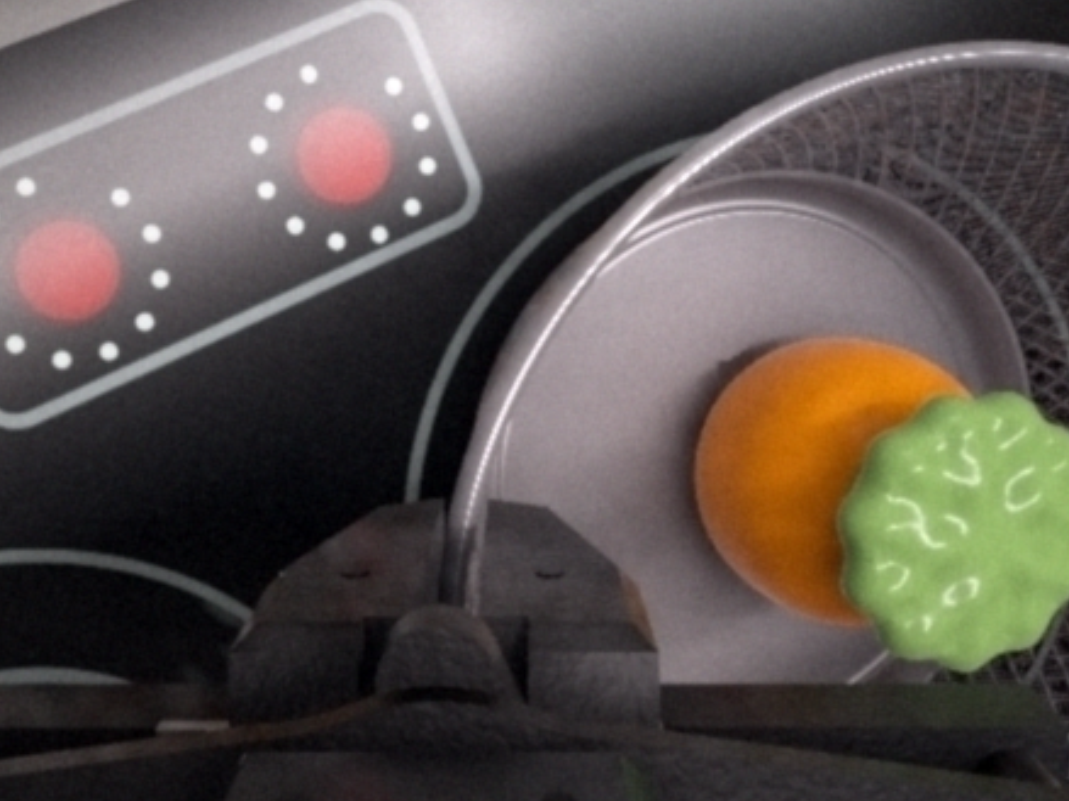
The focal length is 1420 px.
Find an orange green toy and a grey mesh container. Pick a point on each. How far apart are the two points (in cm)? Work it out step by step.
Orange green toy: pixel (809, 500), depth ≈ 18.3 cm
Grey mesh container: pixel (588, 422), depth ≈ 20.6 cm
Gap across the image ≈ 2.9 cm
Depth gap = 20.6 - 18.3 = 2.3 cm
Total distance = √(gap across the image² + depth gap²) = √(2.9² + 2.3²) = 3.7 cm
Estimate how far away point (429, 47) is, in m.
0.195
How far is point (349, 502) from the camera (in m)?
0.201
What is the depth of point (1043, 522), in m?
0.173
